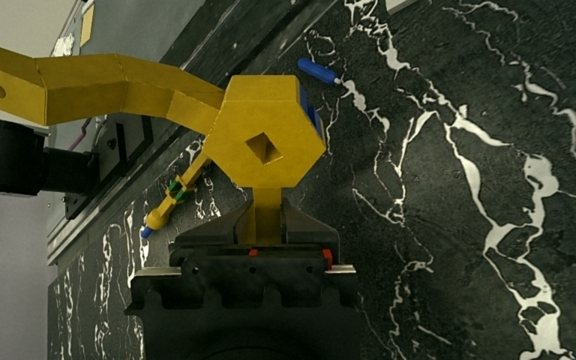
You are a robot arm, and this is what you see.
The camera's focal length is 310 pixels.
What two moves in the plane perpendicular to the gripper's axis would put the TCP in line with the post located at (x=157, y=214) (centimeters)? Move the gripper 13.2cm left and 2.9cm down.
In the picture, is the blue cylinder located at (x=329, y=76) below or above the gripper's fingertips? In the picture, the blue cylinder located at (x=329, y=76) is above the gripper's fingertips.
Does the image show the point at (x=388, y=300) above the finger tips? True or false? False.
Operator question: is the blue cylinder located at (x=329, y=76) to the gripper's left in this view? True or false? False.
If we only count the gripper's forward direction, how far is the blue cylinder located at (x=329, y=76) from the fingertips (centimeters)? Roughly 3.7cm.
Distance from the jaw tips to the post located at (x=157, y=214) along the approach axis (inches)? 5.3in in the pointing direction.
